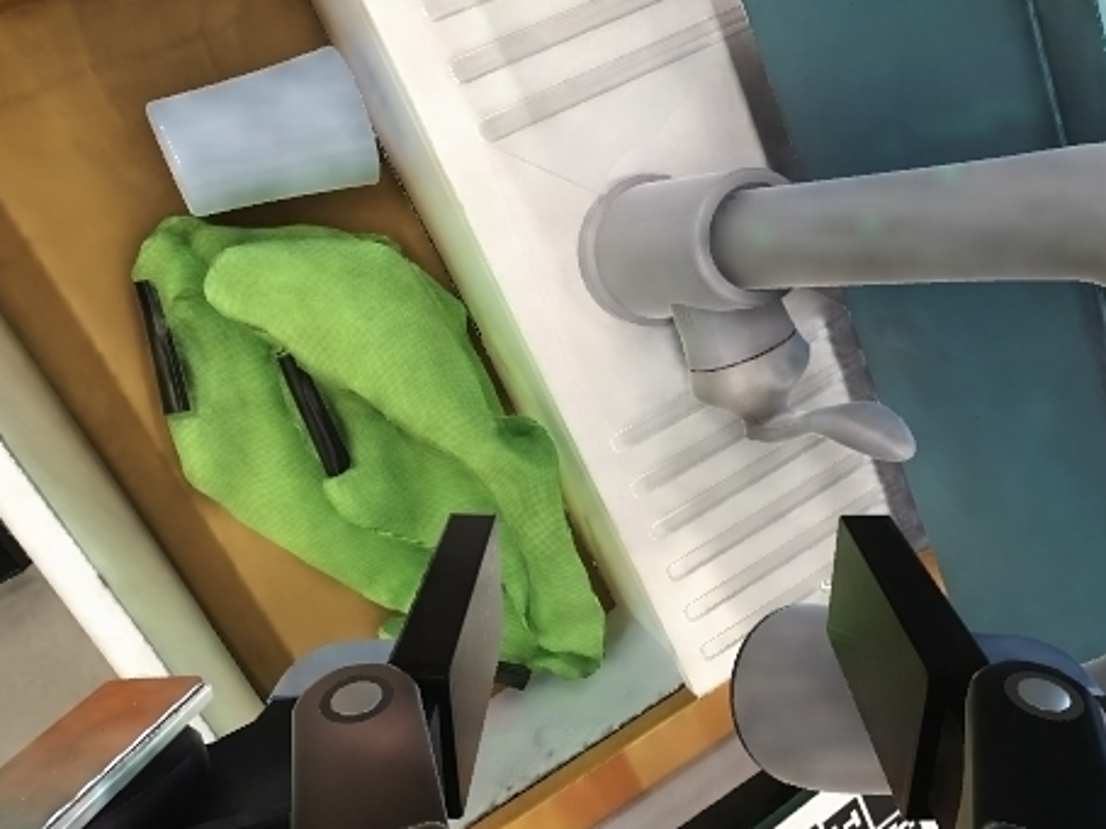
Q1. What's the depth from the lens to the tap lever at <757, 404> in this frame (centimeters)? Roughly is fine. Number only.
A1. 24

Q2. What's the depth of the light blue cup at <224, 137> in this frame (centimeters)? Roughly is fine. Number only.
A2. 27

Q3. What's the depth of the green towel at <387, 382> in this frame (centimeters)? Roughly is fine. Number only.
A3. 29

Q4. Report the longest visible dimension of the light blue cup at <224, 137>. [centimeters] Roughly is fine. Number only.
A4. 7

